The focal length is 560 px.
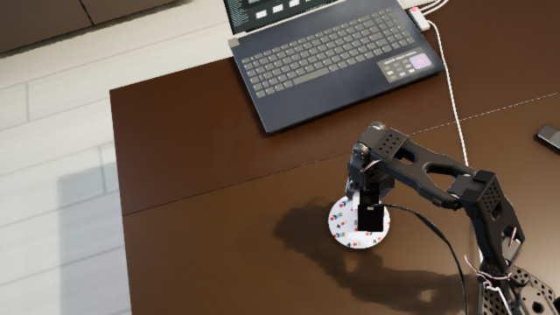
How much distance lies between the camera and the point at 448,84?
3.480 ft

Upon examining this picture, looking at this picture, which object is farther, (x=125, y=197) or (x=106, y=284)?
(x=106, y=284)

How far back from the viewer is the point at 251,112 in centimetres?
108.4

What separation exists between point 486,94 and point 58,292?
1.076m

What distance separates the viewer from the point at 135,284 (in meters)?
0.920

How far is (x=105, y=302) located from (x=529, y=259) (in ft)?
3.114

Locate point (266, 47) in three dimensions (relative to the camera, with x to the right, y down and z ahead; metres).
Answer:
(-0.028, -0.223, 1.144)

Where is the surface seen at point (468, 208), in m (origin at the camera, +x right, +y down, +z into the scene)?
(0.224, 0.061, 0.669)

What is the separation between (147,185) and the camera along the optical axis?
3.356 feet

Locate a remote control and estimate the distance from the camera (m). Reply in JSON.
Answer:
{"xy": [551, 136], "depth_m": 0.958}

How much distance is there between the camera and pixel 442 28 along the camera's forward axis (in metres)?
1.139

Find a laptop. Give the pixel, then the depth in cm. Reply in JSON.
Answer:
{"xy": [355, 37], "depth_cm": 112.7}

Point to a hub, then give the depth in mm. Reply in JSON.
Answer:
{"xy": [418, 18], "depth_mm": 1146}

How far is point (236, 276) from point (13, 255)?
2.677ft

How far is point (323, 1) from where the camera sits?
1.173m

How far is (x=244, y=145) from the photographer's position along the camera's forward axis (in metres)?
1.043

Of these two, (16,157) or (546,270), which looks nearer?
(546,270)

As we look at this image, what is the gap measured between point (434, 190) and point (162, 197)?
51.0 centimetres

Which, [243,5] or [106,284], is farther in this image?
[106,284]

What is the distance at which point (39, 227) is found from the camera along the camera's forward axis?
1477 millimetres
